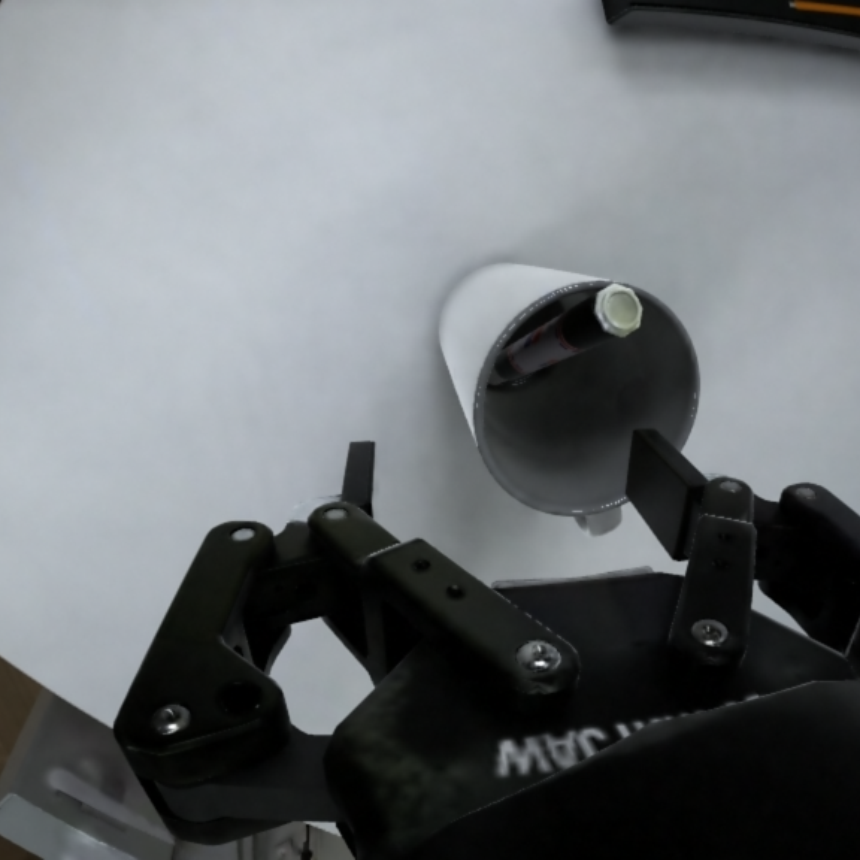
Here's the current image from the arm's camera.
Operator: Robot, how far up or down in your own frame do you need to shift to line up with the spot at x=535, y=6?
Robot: up: 18.0 cm
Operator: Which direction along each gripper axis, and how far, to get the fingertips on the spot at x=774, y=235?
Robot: right: 20.2 cm, up: 6.9 cm, forward: 16.2 cm
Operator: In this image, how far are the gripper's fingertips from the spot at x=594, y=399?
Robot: 10.9 cm
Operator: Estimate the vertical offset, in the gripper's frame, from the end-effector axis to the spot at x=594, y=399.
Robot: down: 1.4 cm
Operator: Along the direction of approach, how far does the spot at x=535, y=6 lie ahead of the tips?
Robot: 15.4 cm
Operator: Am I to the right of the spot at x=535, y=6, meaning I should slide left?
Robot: nope
